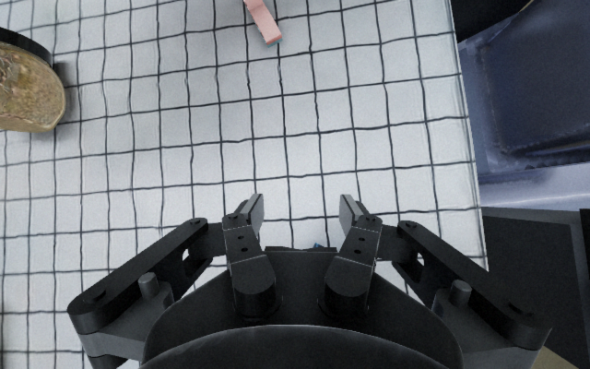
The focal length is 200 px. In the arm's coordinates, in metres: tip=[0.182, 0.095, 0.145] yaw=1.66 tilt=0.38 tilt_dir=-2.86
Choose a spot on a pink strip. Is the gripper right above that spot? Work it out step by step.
Pink strip: pixel (259, 13)
Where the gripper would land: (306, 204)
Offset right in the picture ≈ -0.056 m
Offset up in the picture ≈ 0.224 m
Picture right, in the arm's axes = (cos(yaw), sin(yaw)) = (cos(1.66), sin(1.66)) = (-0.089, 0.996)
Picture up, in the arm's axes = (-sin(yaw), cos(yaw)) = (-0.996, -0.089)
Move = offset right × picture right + offset up × picture up = -0.056 × (-0.089, 0.996) + 0.224 × (-0.996, -0.089) = (-0.218, -0.076) m
New position = tip + move = (0.182, 0.095) + (-0.218, -0.076) = (-0.036, 0.019) m
Length of the move = √((-0.218)² + (-0.076)²) = 0.231 m
Lined up (within 0.02 m)? 0.231 ≥ 0.02, so no
